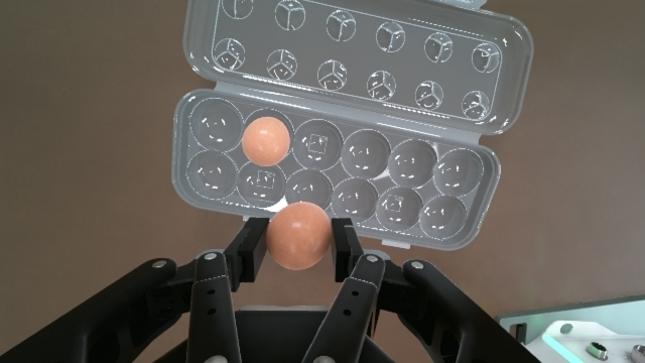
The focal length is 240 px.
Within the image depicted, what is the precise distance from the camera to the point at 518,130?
0.810 ft

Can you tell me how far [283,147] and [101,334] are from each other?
15.2 cm

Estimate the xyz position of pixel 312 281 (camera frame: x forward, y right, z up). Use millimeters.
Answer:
(286, -12, -121)

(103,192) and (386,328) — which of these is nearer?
(103,192)

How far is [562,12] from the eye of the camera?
221 millimetres

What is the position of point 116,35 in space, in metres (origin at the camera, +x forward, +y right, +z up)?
(0.217, -0.189, 0.134)

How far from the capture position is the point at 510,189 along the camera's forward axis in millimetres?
263

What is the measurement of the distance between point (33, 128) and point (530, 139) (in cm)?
50.8

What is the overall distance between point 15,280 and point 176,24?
0.349m

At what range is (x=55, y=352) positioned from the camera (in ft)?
0.197

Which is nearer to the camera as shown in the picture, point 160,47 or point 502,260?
point 160,47

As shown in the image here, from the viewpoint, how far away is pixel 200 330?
0.063 m

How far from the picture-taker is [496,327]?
71 millimetres

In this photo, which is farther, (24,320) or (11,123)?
(24,320)

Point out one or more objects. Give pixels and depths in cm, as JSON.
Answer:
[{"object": "brown egg", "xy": [302, 242], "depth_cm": 13.2}]

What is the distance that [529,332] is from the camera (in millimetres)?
302

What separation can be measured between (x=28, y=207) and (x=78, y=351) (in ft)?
1.050

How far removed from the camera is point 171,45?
22.0 cm
